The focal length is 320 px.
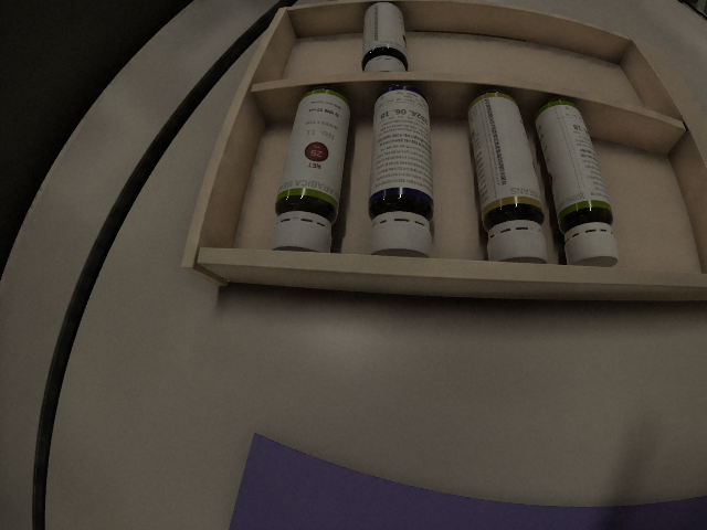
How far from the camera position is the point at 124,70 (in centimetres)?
22.3

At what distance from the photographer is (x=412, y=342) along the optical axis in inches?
4.51

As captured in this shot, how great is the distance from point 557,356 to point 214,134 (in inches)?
7.99

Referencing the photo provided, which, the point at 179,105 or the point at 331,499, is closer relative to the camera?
the point at 331,499

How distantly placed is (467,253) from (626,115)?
0.391ft

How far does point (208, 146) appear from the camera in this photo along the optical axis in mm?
160

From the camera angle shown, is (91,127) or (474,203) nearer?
(474,203)

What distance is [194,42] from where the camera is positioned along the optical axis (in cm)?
20.8

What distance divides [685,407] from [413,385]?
143 mm

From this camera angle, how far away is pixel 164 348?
126 millimetres

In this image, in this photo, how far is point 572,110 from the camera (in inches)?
4.19

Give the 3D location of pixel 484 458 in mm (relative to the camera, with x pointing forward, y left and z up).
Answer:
(97, -49, -72)

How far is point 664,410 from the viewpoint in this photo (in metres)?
0.09

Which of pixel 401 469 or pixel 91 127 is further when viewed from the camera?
pixel 91 127

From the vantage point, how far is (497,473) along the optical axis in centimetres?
9.4

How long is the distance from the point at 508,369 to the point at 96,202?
250 millimetres

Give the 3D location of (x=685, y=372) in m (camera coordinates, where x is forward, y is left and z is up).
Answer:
(0.088, -0.160, -0.052)
